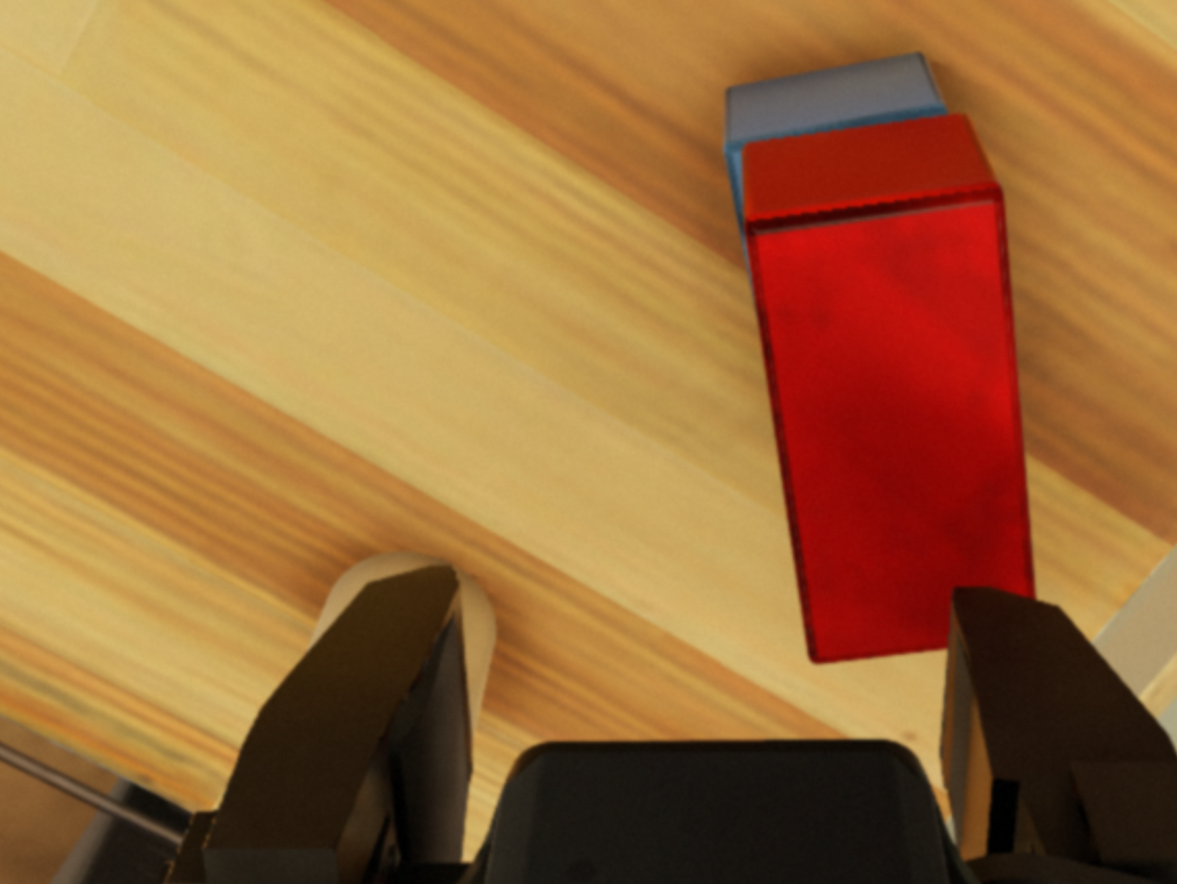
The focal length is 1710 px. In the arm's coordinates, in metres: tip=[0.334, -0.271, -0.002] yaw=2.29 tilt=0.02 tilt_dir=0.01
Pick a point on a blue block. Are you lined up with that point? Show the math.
Blue block: pixel (880, 100)
Where the gripper would land: (719, 370)
Offset right in the picture ≈ 0.021 m
Offset up in the picture ≈ 0.048 m
Picture right, in the arm's axes = (cos(yaw), sin(yaw)) = (cos(2.29), sin(2.29)) = (-0.659, 0.752)
Picture up, in the arm's axes = (-sin(yaw), cos(yaw)) = (-0.752, -0.659)
Move = offset right * picture right + offset up * picture up = 0.021 * (-0.659, 0.752) + 0.048 * (-0.752, -0.659) = (-0.050, -0.016) m
Goal = tip + move = (0.334, -0.271) + (-0.050, -0.016) = (0.284, -0.287) m
Distance to move = sqrt((-0.050)^2 + (-0.016)^2) = 0.052 m
Lined up (within 0.02 m)? 0.052 >= 0.02, so no
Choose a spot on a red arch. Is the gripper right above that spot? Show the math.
Red arch: pixel (905, 253)
Where the gripper would land: (719, 370)
Offset right in the picture ≈ 0.021 m
Offset up in the picture ≈ 0.041 m
Picture right, in the arm's axes = (cos(yaw), sin(yaw)) = (cos(2.29), sin(2.29)) = (-0.659, 0.752)
Picture up, in the arm's axes = (-sin(yaw), cos(yaw)) = (-0.752, -0.659)
Move = offset right * picture right + offset up * picture up = 0.021 * (-0.659, 0.752) + 0.041 * (-0.752, -0.659) = (-0.045, -0.011) m
Goal = tip + move = (0.334, -0.271) + (-0.045, -0.011) = (0.289, -0.282) m
Distance to move = sqrt((-0.045)^2 + (-0.011)^2) = 0.046 m
Lined up (within 0.02 m)? 0.046 >= 0.02, so no
